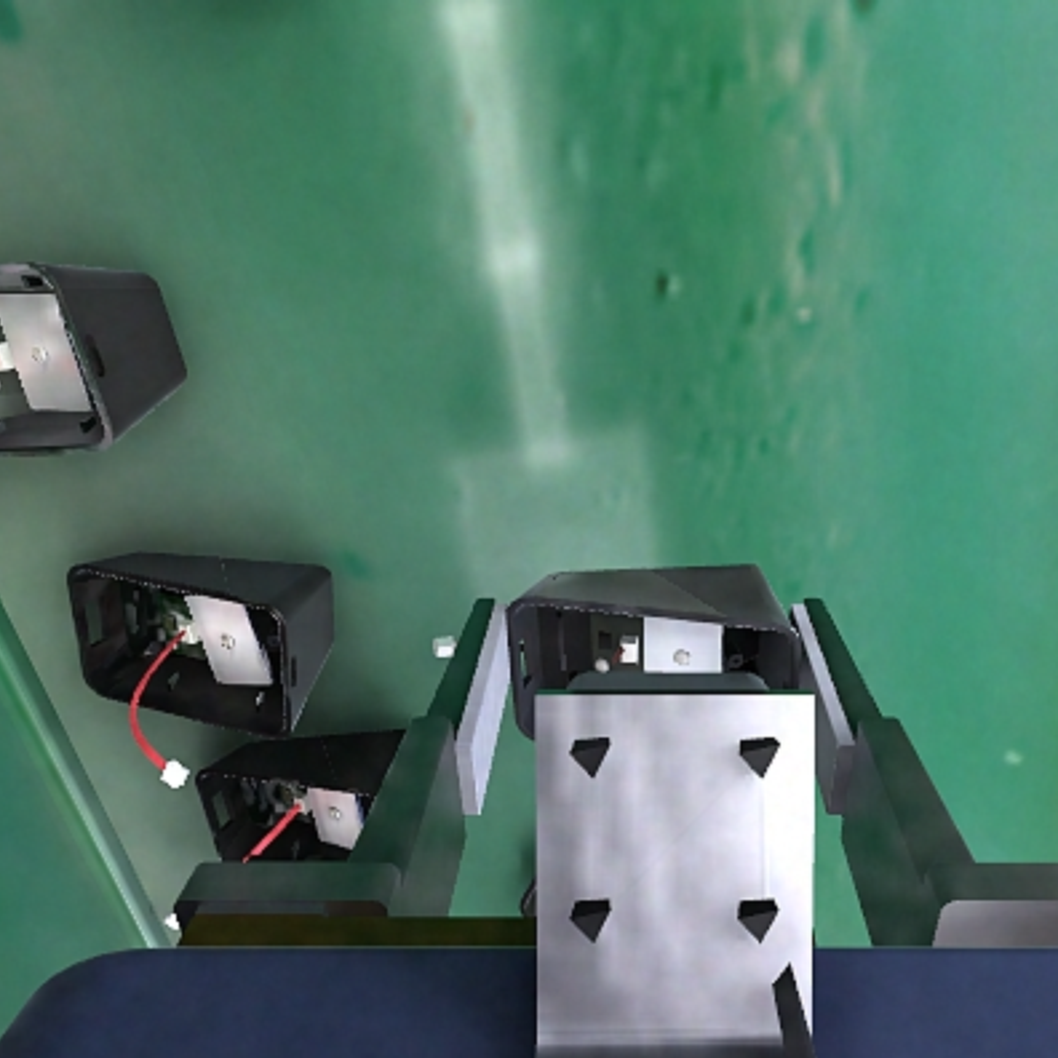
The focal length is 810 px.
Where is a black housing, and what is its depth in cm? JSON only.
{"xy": [188, 666], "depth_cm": 23.9}
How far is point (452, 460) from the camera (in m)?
0.24
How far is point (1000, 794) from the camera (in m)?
0.34
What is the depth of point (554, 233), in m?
0.22
